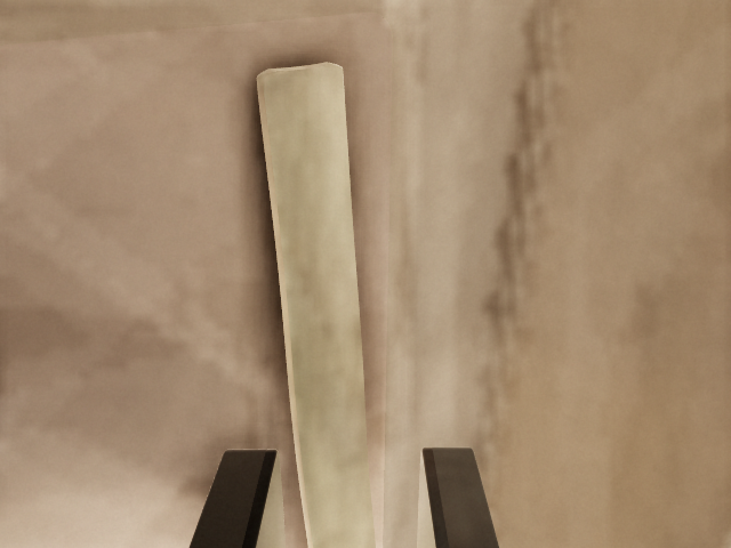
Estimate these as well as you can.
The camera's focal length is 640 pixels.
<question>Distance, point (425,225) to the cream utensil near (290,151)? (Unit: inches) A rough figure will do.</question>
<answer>about 1 in</answer>
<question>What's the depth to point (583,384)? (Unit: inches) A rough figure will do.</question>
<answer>about 4 in</answer>
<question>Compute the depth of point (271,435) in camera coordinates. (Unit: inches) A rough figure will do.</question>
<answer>about 4 in</answer>
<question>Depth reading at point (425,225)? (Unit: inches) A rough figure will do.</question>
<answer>about 3 in</answer>
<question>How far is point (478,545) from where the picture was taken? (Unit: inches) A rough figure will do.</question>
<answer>about 3 in</answer>
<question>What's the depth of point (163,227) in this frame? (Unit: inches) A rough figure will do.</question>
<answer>about 3 in</answer>
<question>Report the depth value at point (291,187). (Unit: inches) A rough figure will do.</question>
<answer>about 3 in</answer>
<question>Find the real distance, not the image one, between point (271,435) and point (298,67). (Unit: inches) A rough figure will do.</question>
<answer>about 2 in</answer>
